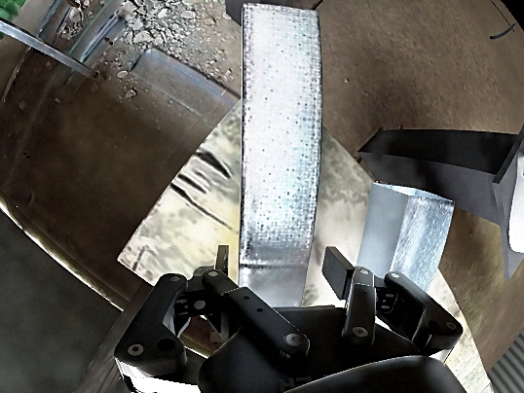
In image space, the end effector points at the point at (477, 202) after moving up.
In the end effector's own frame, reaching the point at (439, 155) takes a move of 0.369 metres to the right, 0.098 metres up and 0.212 metres forward.
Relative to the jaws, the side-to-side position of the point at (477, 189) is 0.383 metres to the right.
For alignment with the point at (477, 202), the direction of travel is right.
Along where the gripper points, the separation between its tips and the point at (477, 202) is 0.123 metres.
